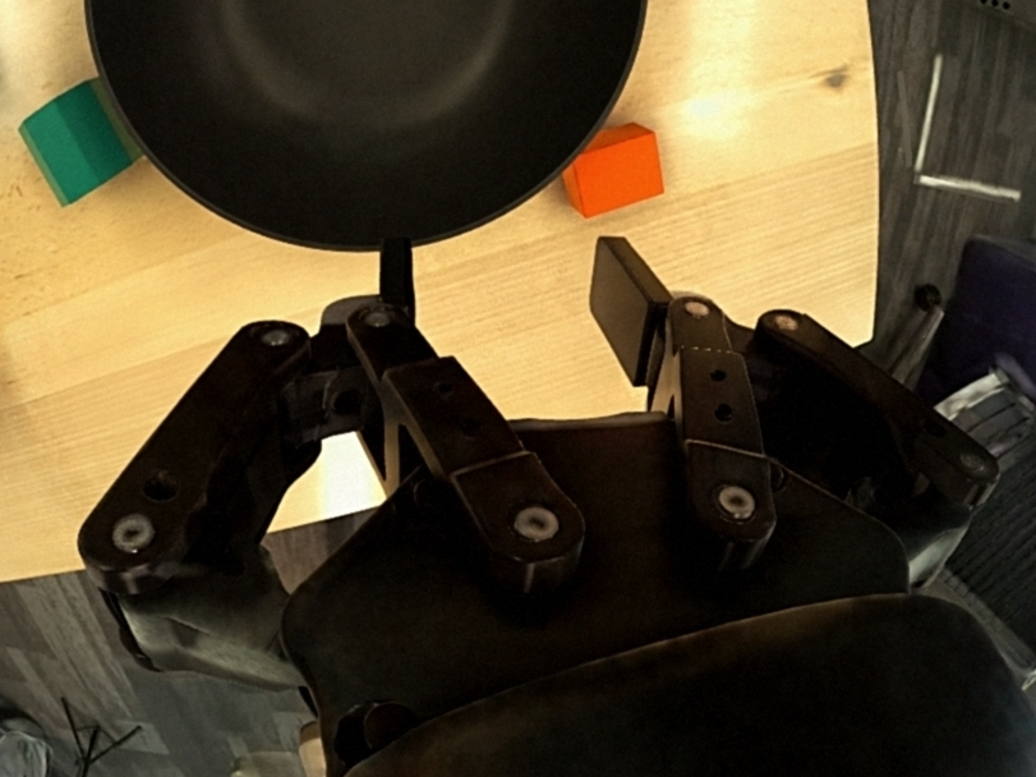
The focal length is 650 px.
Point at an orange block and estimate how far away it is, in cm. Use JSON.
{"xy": [615, 165], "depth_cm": 24.9}
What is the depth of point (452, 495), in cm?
7.8
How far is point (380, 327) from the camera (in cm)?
11.4
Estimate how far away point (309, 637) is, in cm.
6.3
